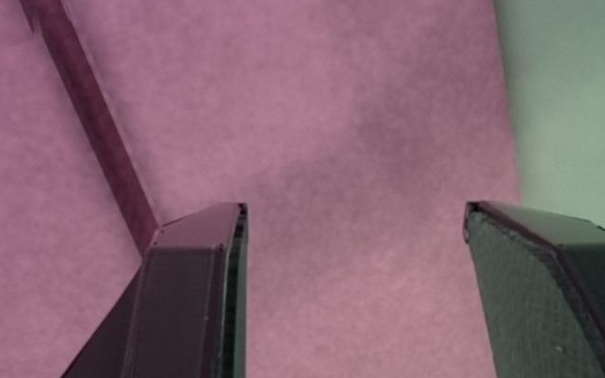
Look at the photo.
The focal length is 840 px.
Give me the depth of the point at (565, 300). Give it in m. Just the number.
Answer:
0.072
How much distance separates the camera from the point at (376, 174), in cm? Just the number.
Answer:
19.5
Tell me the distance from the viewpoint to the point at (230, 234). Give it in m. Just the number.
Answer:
0.084
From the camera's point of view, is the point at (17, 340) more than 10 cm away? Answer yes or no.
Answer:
Yes
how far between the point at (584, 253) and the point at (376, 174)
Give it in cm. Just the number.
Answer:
12.0
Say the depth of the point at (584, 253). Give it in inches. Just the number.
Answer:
3.0
